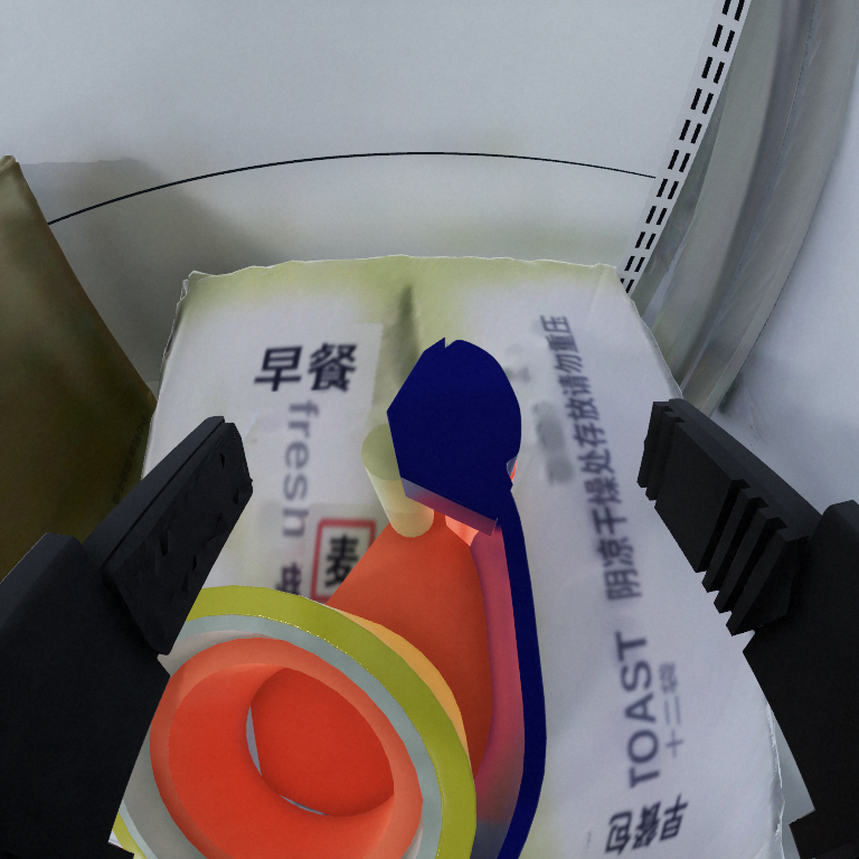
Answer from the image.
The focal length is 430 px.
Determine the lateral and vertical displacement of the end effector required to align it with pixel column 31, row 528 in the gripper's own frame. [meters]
0.237 m to the left, then 0.094 m down
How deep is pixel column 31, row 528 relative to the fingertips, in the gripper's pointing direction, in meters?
0.064 m
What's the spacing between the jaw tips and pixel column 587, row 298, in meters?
0.208 m
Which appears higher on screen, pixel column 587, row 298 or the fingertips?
pixel column 587, row 298
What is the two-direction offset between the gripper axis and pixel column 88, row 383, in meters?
0.231 m to the left, then 0.038 m down
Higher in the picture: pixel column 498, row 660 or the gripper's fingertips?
the gripper's fingertips
